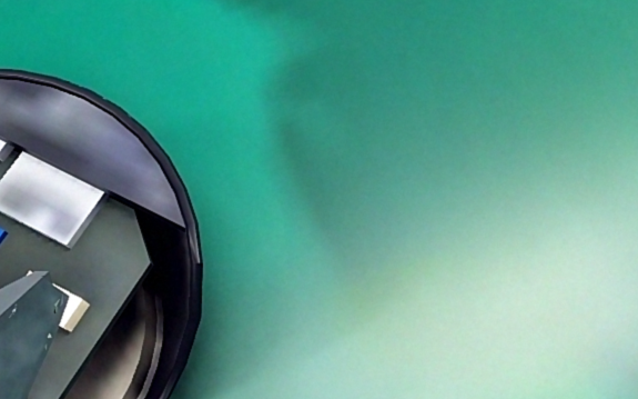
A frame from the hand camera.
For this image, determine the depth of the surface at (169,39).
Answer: Approximately 7.5 in.
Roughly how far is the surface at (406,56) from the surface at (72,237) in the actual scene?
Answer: Around 3.1 in.
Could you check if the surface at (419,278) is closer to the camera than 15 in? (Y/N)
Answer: Y.
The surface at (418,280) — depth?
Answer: About 6.3 in.
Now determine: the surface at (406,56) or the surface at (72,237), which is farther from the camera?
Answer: Looks like the surface at (406,56).
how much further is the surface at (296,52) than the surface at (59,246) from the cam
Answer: About 1.7 in further away.
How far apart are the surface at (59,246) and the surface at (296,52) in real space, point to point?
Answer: They're about 2.7 in apart.
